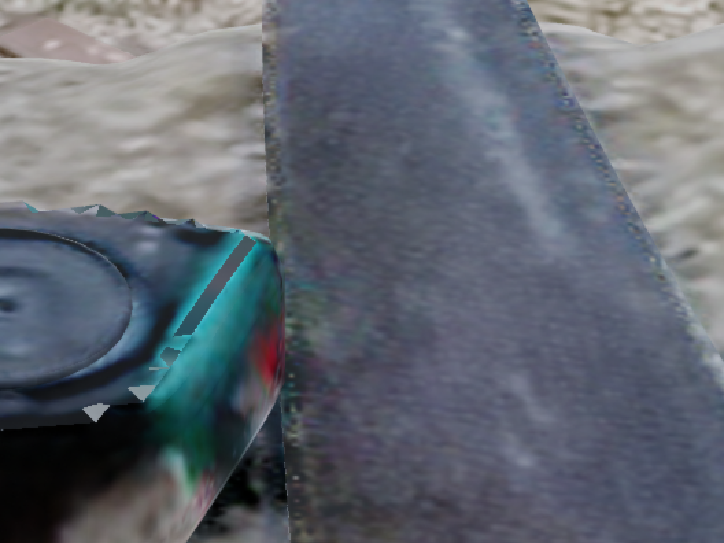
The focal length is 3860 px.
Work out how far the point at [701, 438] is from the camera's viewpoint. ~26.5 inches
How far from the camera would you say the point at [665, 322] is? ~27.8 inches
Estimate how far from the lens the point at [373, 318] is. ~27.6 inches
